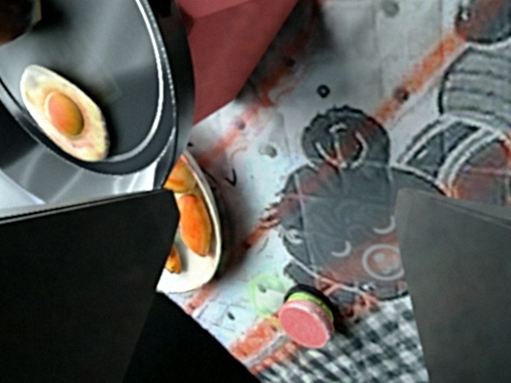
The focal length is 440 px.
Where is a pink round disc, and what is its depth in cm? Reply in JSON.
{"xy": [297, 319], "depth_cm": 33.7}
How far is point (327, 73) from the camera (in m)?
0.26
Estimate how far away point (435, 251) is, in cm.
8.5
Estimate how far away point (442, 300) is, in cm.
8.2
